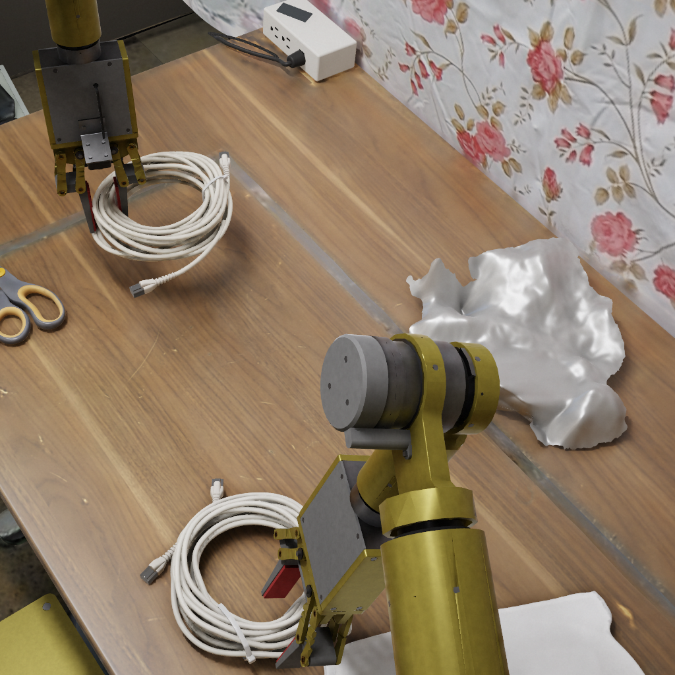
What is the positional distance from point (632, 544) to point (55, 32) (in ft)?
2.515

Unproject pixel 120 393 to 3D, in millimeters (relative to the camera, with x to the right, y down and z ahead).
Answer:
(-238, 62, 1160)

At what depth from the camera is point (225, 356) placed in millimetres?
1200

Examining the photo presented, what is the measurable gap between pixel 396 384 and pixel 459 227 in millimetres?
724

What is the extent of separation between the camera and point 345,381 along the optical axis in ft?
2.200

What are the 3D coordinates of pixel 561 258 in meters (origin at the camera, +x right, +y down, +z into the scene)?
(0.263, -0.093, 1.243)

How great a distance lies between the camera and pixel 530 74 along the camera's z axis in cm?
126.0

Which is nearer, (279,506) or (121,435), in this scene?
(279,506)

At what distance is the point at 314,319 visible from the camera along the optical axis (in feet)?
4.076

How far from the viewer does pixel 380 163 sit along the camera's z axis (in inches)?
55.91

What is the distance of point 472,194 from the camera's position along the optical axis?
139.1 cm

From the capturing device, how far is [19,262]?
4.179 ft

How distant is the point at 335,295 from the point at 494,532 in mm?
353

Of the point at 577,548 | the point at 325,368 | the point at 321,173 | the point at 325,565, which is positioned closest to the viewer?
the point at 325,368

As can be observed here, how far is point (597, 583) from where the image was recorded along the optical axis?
3.436 ft

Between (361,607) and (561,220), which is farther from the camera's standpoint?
(561,220)

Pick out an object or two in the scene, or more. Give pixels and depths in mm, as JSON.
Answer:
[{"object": "grey scissors", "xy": [8, 290], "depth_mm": 1229}, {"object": "white power outlet box", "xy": [281, 25], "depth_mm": 1528}, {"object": "crumpled silver foil", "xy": [571, 354], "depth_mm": 1200}, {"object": "white coiled cable", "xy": [232, 641], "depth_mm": 971}]

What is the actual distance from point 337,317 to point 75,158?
347 mm
